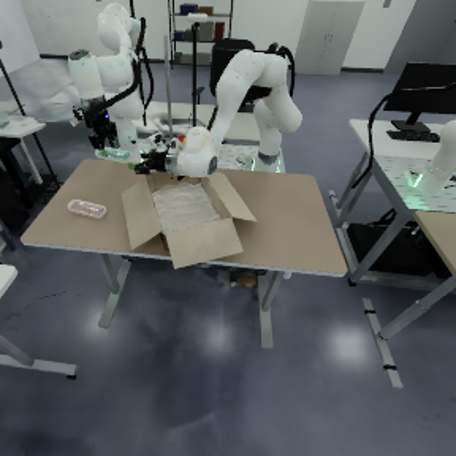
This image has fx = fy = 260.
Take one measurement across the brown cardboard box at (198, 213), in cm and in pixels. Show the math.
True span ~ 46.8 cm
Edges: (127, 227), (245, 205)
Span in pixels = sqrt((245 - 127)**2 + (227 - 205)**2) = 120 px
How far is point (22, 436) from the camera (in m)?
1.259
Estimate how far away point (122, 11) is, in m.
1.020
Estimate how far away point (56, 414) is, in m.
1.322
